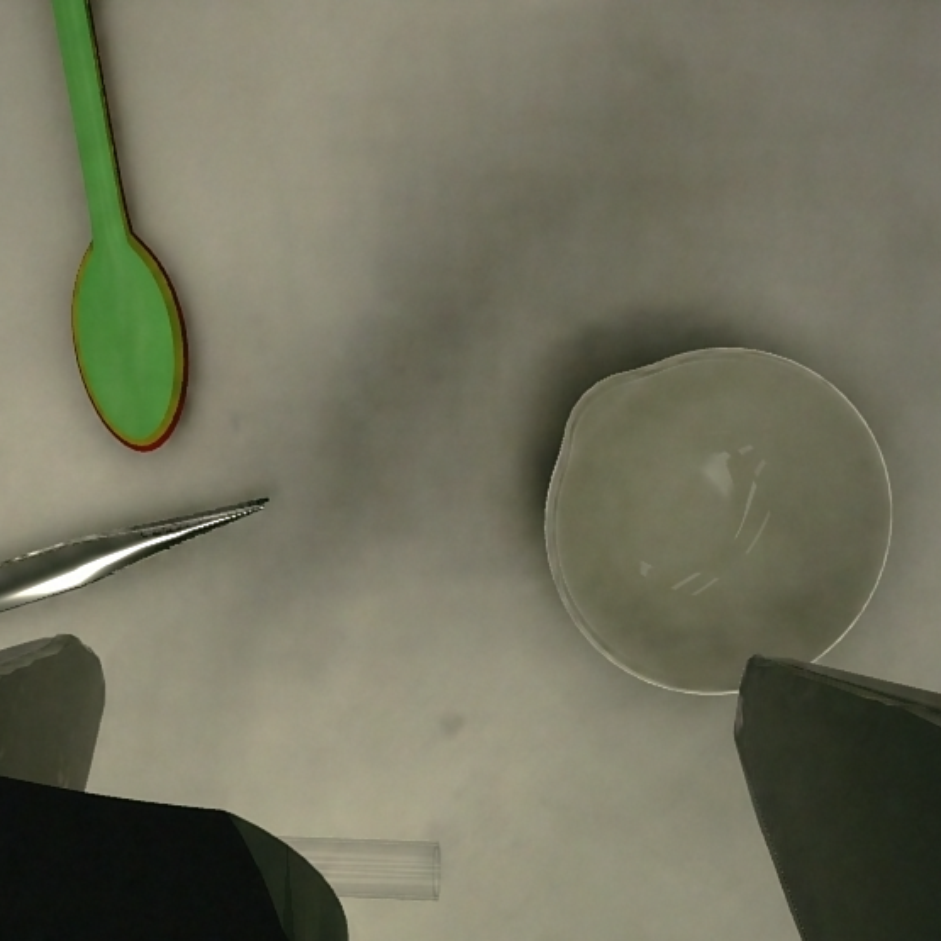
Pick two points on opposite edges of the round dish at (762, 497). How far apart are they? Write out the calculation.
Real size ≈ 6.5 cm
Edge pixels: (551, 572), (886, 467)
Apparent size = √((886 - 551)² + (572 - 467)²) = 351 px
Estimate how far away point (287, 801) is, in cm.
23.6
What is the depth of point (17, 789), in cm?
1.7
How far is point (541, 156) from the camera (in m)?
0.222
